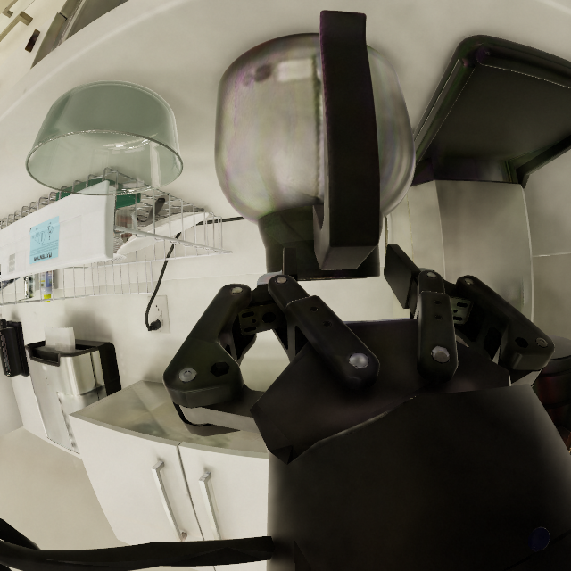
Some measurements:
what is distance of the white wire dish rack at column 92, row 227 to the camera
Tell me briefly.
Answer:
Somewhere near 297 mm.
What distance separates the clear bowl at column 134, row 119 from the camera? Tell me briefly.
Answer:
It's roughly 162 mm from the lens.
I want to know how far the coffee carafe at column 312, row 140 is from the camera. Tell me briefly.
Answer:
The camera is 147 mm from the coffee carafe at column 312, row 140.
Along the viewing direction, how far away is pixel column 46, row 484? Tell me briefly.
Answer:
Depth: 797 mm.
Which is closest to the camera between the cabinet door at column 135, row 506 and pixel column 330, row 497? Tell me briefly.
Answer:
Pixel column 330, row 497 is closest.
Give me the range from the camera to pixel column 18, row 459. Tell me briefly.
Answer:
The depth is 878 mm.
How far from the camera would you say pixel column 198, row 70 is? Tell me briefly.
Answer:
Its depth is about 177 mm.
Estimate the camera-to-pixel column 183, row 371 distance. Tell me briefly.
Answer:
Approximately 78 mm.
